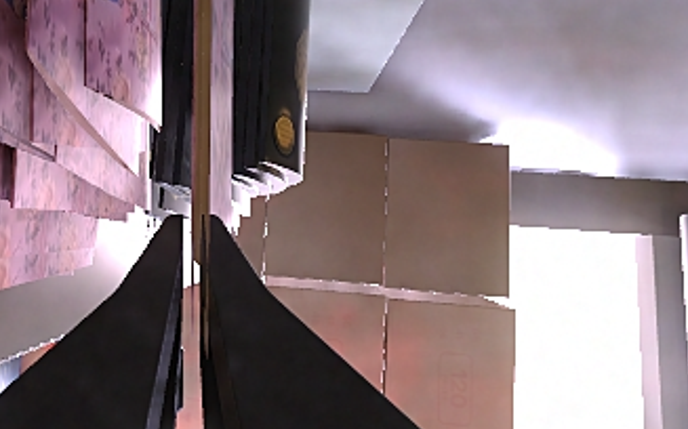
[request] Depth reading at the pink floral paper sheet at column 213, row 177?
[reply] 7.0in
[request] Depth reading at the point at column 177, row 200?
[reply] 35.9in
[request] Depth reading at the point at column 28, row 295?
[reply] 18.9in
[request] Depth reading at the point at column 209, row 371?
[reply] 4.0in
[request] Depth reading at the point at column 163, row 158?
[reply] 30.1in
